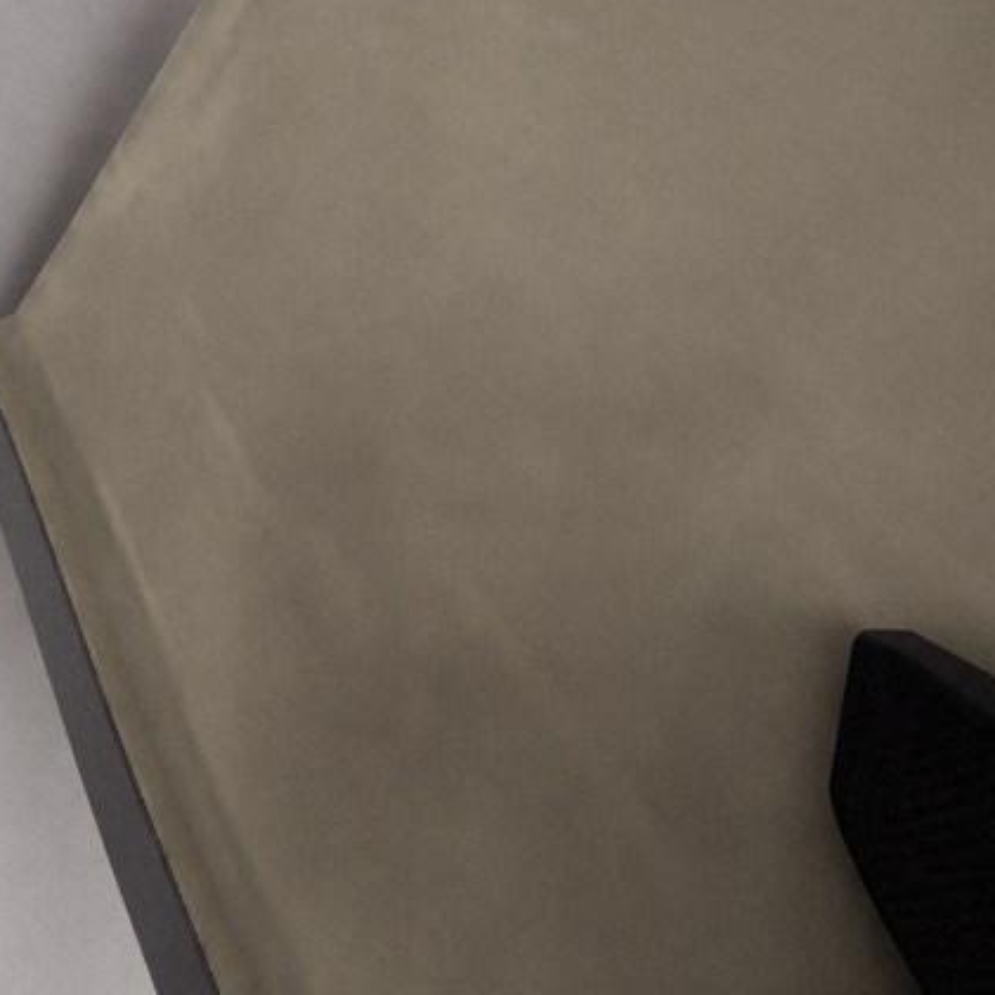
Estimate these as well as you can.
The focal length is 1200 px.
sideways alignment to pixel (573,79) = right by 0.03m
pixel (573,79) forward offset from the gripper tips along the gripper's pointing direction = 0.09m
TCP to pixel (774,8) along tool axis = 0.06m
